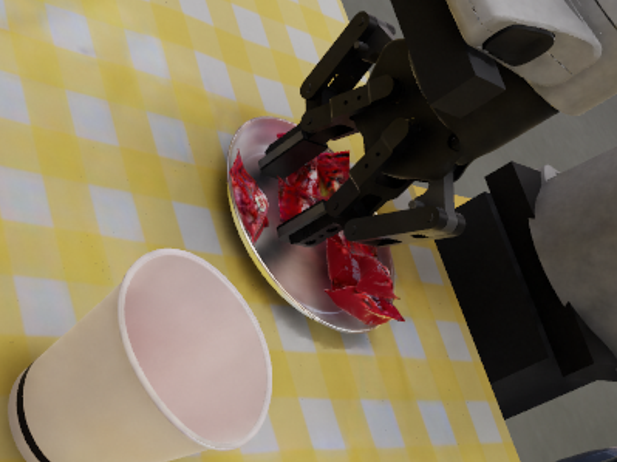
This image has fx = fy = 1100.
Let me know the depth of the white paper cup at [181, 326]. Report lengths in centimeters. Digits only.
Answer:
44.3
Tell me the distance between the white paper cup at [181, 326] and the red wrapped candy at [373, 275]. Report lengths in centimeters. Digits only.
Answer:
20.7
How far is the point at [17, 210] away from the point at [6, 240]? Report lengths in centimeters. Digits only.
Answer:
1.8
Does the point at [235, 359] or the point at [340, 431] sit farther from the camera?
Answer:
point at [340, 431]
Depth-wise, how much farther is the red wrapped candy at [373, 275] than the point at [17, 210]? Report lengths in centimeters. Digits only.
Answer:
15.0
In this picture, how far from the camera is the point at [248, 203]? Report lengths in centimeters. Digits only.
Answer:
58.9
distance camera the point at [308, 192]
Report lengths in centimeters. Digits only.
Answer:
65.8
